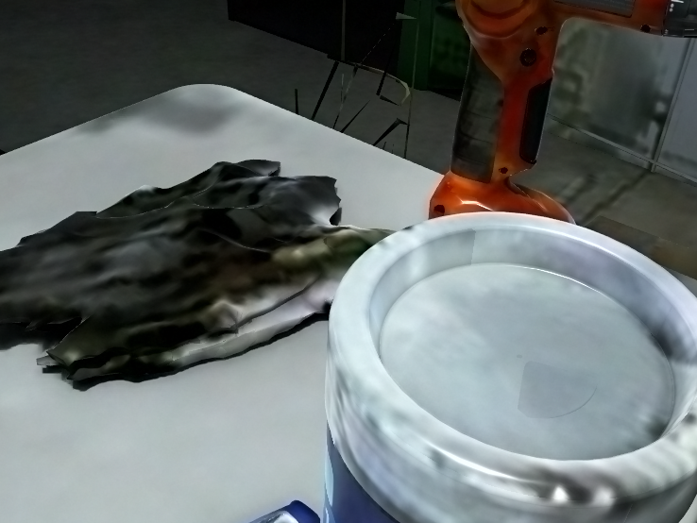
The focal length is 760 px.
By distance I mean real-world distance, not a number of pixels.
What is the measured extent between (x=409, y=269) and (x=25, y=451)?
0.965 feet

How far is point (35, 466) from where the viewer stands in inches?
16.31

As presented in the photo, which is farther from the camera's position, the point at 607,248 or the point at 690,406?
the point at 607,248

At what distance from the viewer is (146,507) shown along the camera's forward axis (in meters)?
0.394

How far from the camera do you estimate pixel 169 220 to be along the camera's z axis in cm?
54.8

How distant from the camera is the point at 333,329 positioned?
192mm

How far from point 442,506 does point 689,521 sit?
0.291 meters

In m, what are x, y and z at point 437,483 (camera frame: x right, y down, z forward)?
(0.019, 0.049, 0.162)

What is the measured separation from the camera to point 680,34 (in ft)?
1.300

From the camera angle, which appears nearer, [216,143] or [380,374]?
[380,374]

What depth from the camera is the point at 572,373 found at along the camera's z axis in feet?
0.652

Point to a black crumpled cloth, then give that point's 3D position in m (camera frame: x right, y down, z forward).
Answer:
[210, 285], at (-0.087, 0.016, 0.495)

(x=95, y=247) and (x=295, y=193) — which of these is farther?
(x=295, y=193)

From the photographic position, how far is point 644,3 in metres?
0.388

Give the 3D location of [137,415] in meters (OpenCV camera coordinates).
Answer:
(-0.120, 0.089, 0.444)

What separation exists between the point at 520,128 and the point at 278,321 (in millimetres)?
197

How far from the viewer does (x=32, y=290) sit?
483mm

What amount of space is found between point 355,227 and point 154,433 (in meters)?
0.216
